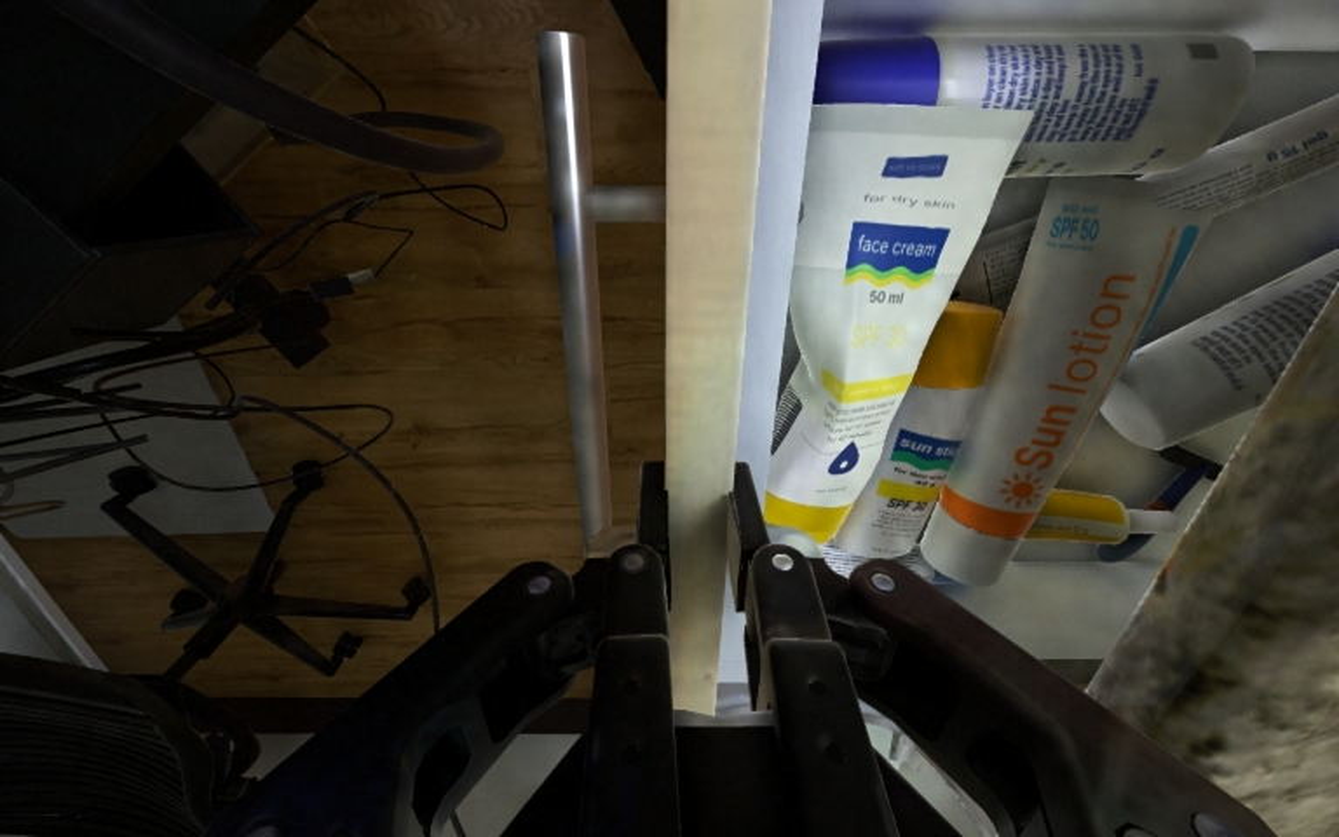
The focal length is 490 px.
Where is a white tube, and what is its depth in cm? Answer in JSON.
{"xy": [1036, 428], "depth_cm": 18.0}
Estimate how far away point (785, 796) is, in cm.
6.2
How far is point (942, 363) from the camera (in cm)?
17.7
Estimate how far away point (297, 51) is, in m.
0.598
